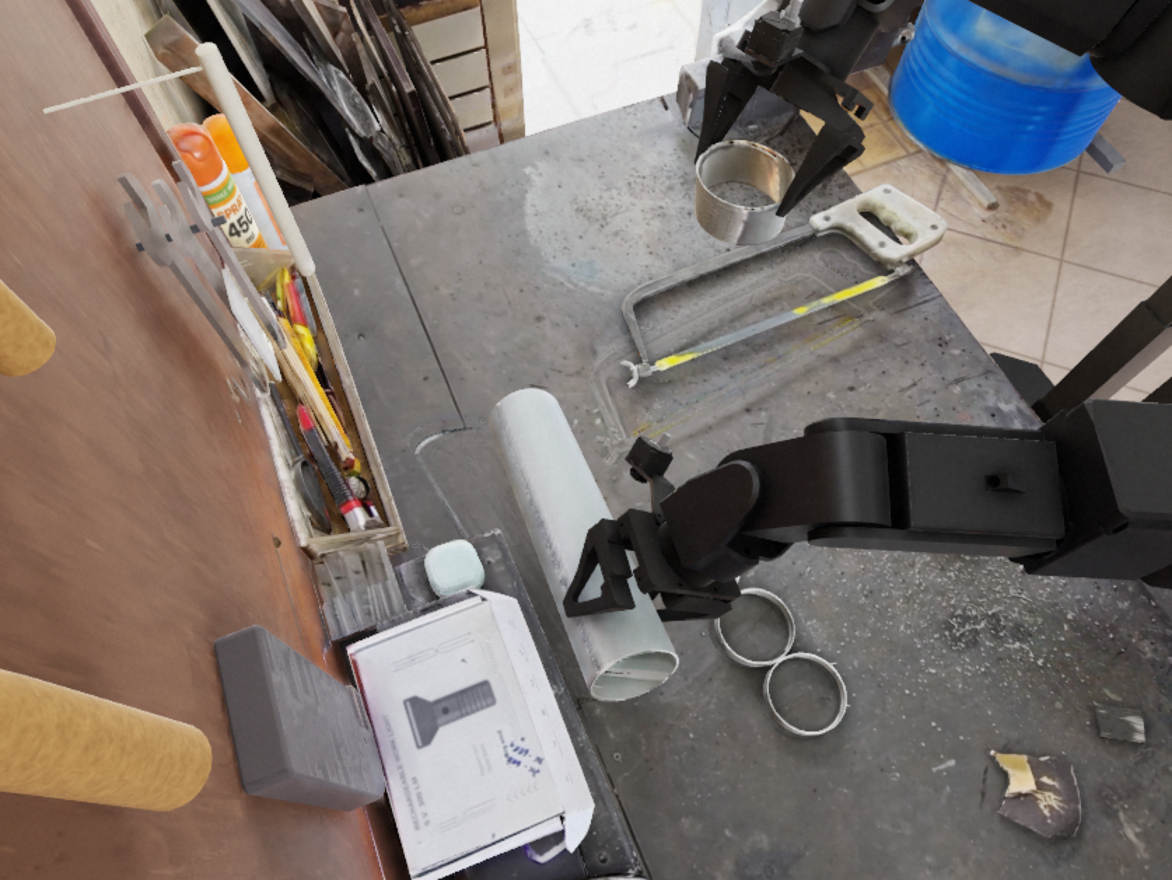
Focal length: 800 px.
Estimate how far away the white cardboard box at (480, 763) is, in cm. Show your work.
Physical size ≈ 18.0 cm
Opposite edges: (437, 611), (505, 851)
Apparent size = √((505 − 437)² + (851 − 611)²) = 249 px
Depth = focal length × physical size / apparent size = 800 × 18.0 / 249 = 57.8 cm
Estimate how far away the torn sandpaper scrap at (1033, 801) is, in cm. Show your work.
Physical size ≈ 6.3 cm
Opposite edges: (1031, 830), (1038, 758)
Apparent size = √((1038 − 1031)² + (830 − 758)²) = 72 px
Depth = focal length × physical size / apparent size = 800 × 6.3 / 72 = 70.0 cm
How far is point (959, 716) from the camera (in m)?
0.75
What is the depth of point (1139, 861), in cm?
69.5
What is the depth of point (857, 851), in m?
0.71
